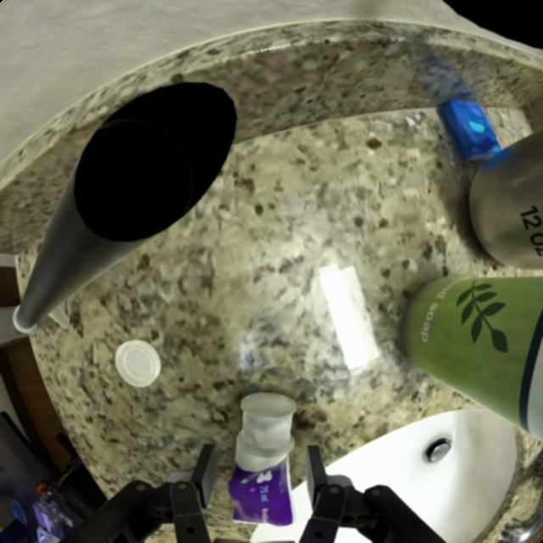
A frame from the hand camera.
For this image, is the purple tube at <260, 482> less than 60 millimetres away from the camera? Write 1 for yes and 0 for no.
0
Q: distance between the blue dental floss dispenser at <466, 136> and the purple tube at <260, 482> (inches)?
10.9 inches
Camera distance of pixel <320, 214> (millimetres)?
157 millimetres
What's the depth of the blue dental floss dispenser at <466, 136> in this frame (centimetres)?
14.1 centimetres
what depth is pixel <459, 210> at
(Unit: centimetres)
15.7 centimetres
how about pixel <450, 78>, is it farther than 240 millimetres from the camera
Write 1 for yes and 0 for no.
0
